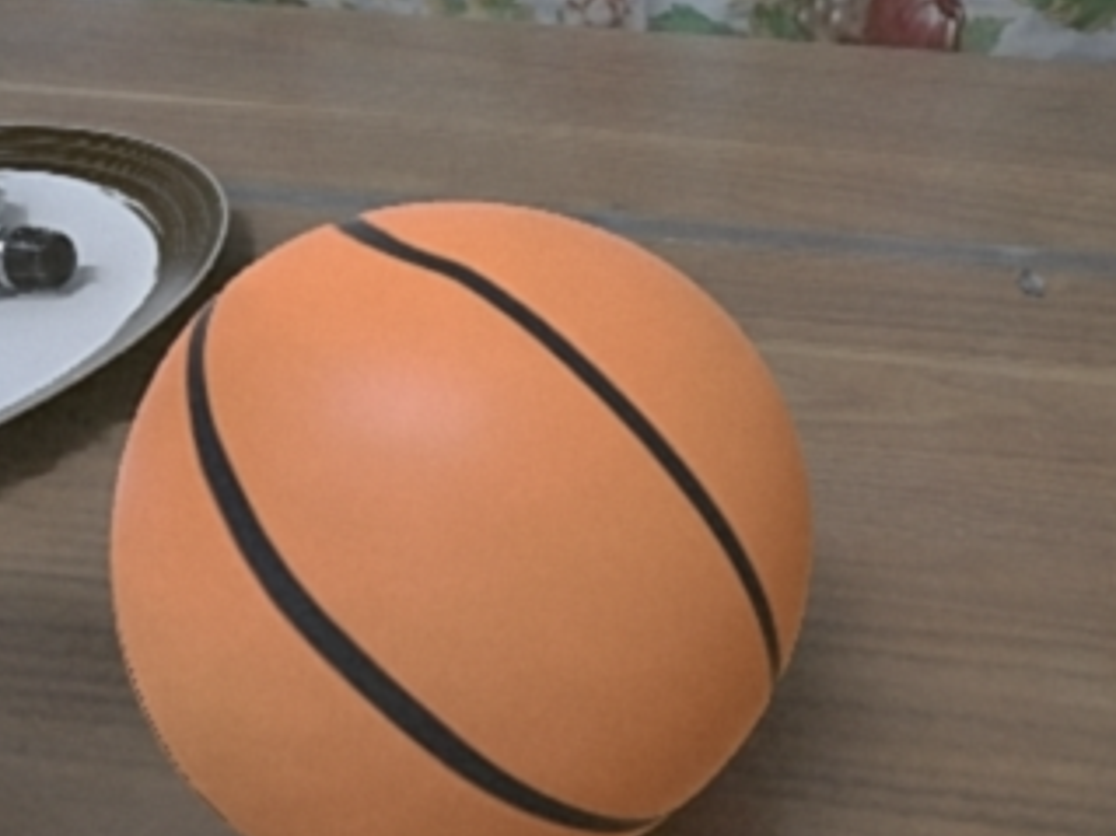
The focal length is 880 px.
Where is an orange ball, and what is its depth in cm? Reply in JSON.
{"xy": [421, 550], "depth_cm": 10.0}
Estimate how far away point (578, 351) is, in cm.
11.2
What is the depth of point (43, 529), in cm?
23.1
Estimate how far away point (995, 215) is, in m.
0.388
